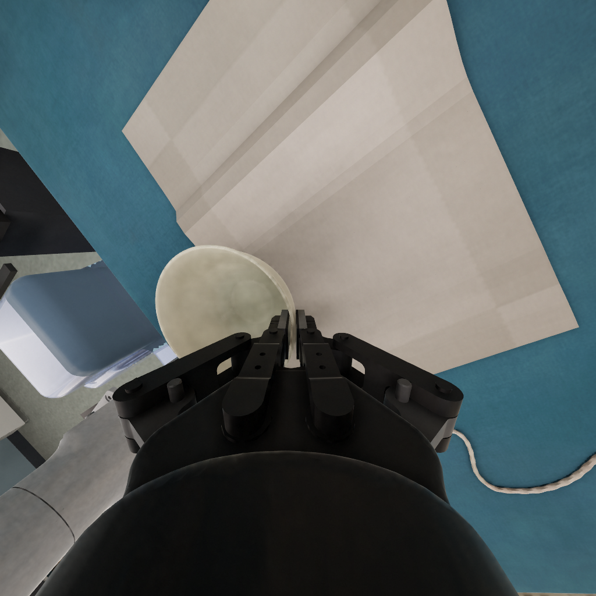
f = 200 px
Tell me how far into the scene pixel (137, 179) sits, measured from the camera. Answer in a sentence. The estimated depth of pixel (137, 179) from the camera is 25.5 centimetres.
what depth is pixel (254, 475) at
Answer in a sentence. Pixel (254, 475) is at a depth of 2.4 centimetres.
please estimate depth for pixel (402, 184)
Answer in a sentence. The depth of pixel (402, 184) is 18.9 centimetres.
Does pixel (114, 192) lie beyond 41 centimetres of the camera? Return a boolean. False
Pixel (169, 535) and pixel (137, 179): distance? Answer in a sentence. The distance of pixel (169, 535) from pixel (137, 179) is about 35.1 centimetres.
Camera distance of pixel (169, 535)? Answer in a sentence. The distance from the camera to pixel (169, 535) is 2.0 centimetres.
